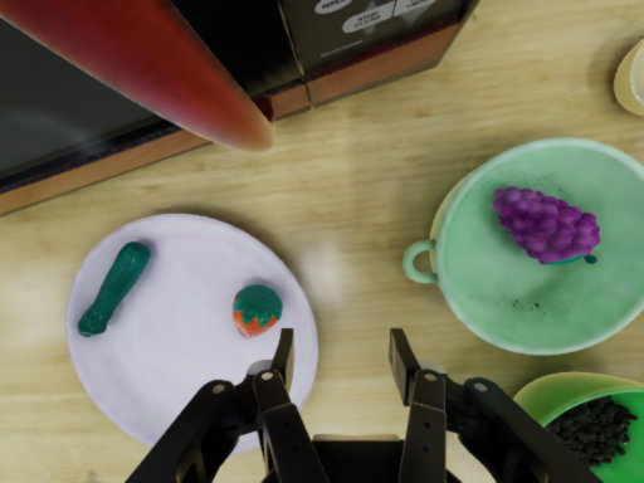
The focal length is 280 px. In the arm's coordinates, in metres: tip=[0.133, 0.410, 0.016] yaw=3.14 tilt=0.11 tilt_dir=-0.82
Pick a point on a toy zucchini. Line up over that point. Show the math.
Toy zucchini: at (138, 259)
Where the gripper would land: (341, 288)
Error right in the image ≈ -0.184 m
Error up in the image ≈ 0.032 m
Image right, in the arm's axes = (cos(yaw), sin(yaw)) = (cos(3.14), sin(3.14)) = (-1.000, 0.002)
Image up, in the arm's axes = (-sin(yaw), cos(yaw)) = (-0.002, -1.000)
Move = error right × image right + error up × image up = -0.184 × (-1.000, 0.002) + 0.032 × (-0.002, -1.000) = (0.184, -0.032) m
Goal = tip + move = (0.133, 0.410) + (0.184, -0.032) = (0.317, 0.378) m
Length of the move = √(0.184² + (-0.032)²) = 0.187 m
Lined up already (within 0.02 m)? 0.187 ≥ 0.02, so no
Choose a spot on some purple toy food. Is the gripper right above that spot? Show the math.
Purple toy food: at (571, 242)
Where the gripper would land: (341, 288)
Error right in the image ≈ 0.167 m
Error up in the image ≈ 0.054 m
Image right, in the arm's axes = (cos(yaw), sin(yaw)) = (cos(3.14), sin(3.14)) = (-1.000, 0.002)
Image up, in the arm's axes = (-sin(yaw), cos(yaw)) = (-0.002, -1.000)
Move = error right × image right + error up × image up = 0.167 × (-1.000, 0.002) + 0.054 × (-0.002, -1.000) = (-0.167, -0.054) m
Goal = tip + move = (0.133, 0.410) + (-0.167, -0.054) = (-0.034, 0.356) m
Length of the move = √((-0.167)² + (-0.054)²) = 0.176 m
Lined up (within 0.02 m)? 0.176 ≥ 0.02, so no
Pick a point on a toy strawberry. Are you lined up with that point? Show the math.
Toy strawberry: at (248, 316)
Where the gripper would land: (341, 288)
Error right in the image ≈ -0.077 m
Error up in the image ≈ -0.010 m
Image right, in the arm's axes = (cos(yaw), sin(yaw)) = (cos(3.14), sin(3.14)) = (-1.000, 0.002)
Image up, in the arm's axes = (-sin(yaw), cos(yaw)) = (-0.002, -1.000)
Move = error right × image right + error up × image up = -0.077 × (-1.000, 0.002) + (-0.010) × (-0.002, -1.000) = (0.077, 0.010) m
Goal = tip + move = (0.133, 0.410) + (0.077, 0.010) = (0.210, 0.420) m
Length of the move = √(0.077² + 0.010²) = 0.078 m
Lined up (within 0.02 m)? 0.078 ≥ 0.02, so no
